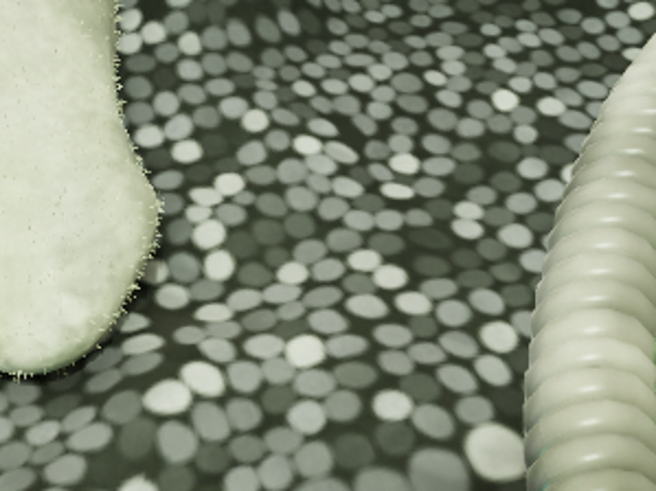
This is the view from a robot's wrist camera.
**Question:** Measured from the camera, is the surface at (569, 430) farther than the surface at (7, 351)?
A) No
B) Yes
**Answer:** A

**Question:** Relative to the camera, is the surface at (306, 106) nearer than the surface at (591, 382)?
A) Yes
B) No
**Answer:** B

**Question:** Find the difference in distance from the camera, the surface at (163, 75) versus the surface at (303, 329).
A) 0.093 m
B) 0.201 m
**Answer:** A

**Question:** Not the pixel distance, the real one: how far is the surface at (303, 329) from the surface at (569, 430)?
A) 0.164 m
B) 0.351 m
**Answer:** B

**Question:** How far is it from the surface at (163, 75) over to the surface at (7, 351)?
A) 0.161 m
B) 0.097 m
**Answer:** A

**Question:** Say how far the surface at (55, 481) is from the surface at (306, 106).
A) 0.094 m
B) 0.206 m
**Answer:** B

